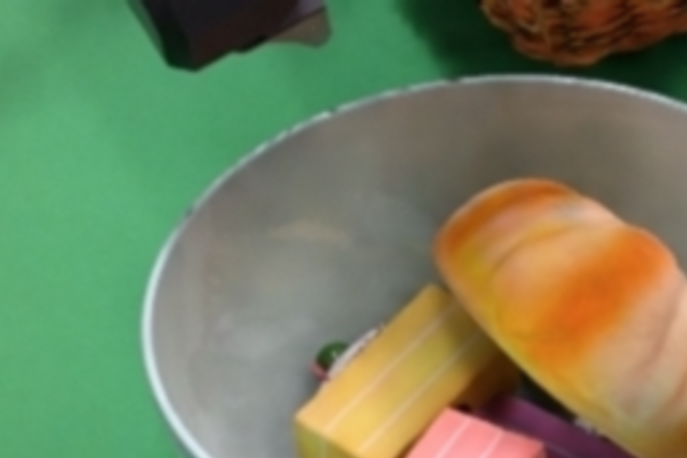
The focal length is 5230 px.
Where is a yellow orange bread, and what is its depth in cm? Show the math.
Location: (648, 384)
Opposite edges: (550, 393), (677, 266)
Size in pixels = √((677 − 550)² + (393 − 266)²) = 180 px
Physical size ≈ 5.1 cm
Depth = focal length × physical size / size in pixels = 5230 × 5.1 / 180 = 148.2 cm
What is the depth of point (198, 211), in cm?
147.0
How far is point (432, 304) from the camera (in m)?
1.509
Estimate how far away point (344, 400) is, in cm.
148.9
